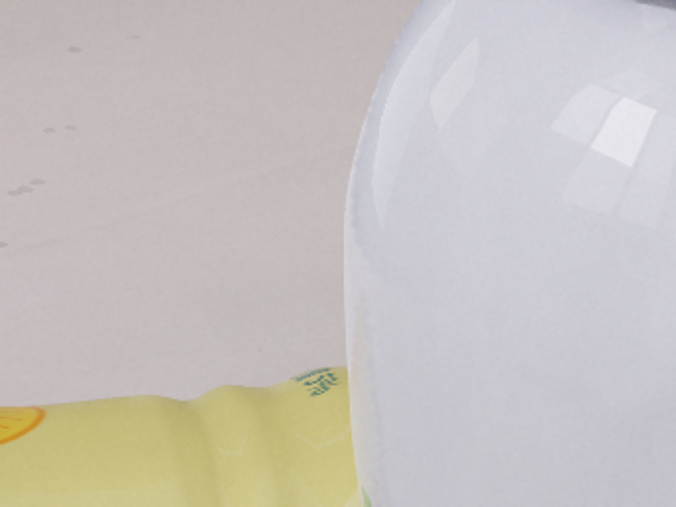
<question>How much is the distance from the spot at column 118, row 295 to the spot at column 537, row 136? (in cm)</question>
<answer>30.2</answer>
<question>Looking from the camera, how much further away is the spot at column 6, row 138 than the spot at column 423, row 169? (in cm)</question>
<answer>33.7</answer>
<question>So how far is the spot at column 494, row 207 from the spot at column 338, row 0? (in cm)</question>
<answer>39.4</answer>
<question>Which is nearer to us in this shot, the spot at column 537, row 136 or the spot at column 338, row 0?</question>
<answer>spot at column 537, row 136</answer>
